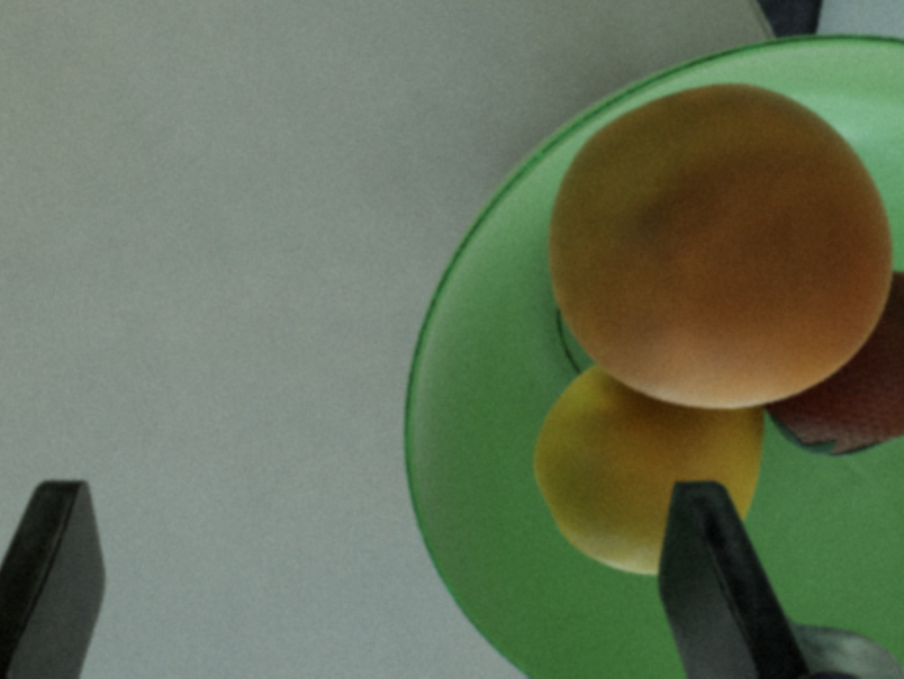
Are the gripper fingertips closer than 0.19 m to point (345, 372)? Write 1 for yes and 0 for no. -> 1
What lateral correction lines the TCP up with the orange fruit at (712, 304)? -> 0.06 m to the right
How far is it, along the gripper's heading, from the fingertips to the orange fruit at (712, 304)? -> around 0.04 m
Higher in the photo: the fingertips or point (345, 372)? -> point (345, 372)
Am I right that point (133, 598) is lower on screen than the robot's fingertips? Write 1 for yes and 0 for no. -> 1
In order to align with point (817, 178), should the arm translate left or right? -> right
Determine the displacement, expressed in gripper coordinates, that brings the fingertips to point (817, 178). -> 0.08 m to the right, 0.03 m up, 0.05 m forward
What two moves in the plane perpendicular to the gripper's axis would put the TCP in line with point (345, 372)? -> 0.01 m to the left, 0.05 m down
